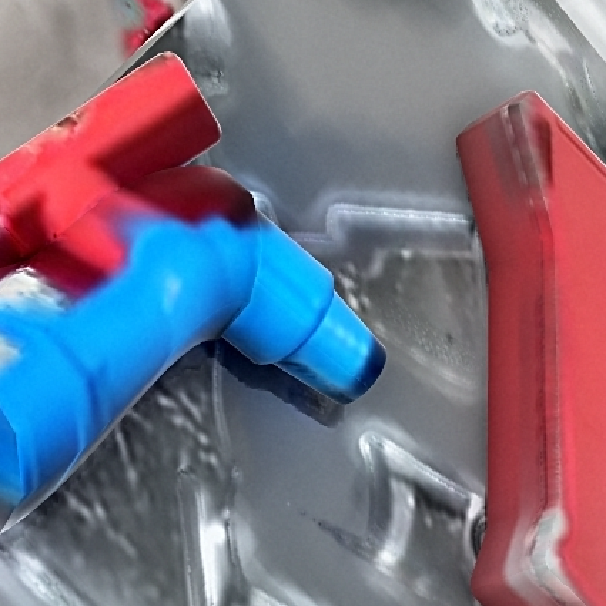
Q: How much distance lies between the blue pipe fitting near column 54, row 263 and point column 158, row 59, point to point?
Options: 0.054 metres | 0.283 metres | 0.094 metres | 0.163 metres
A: 0.054 metres
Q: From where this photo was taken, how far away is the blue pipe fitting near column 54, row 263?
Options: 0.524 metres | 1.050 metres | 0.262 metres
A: 0.262 metres
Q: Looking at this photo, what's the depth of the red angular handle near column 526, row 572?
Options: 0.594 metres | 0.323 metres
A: 0.323 metres
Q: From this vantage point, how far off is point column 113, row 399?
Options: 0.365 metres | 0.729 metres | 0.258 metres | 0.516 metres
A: 0.258 metres
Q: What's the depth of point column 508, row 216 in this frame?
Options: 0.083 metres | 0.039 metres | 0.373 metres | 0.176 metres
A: 0.373 metres
